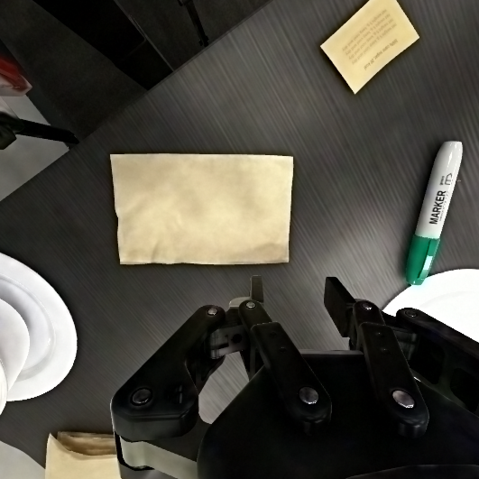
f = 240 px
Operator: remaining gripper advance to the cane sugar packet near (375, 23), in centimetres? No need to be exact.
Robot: approximately 7 centimetres
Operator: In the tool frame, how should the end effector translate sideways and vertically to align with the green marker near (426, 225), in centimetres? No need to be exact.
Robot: right 14 centimetres, up 3 centimetres
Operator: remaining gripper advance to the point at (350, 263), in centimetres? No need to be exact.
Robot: approximately 8 centimetres
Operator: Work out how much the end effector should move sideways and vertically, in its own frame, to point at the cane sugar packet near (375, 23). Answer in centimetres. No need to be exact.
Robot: right 7 centimetres, up 19 centimetres
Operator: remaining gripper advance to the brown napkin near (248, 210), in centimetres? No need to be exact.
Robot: approximately 7 centimetres
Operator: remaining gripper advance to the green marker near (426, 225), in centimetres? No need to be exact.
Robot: approximately 6 centimetres
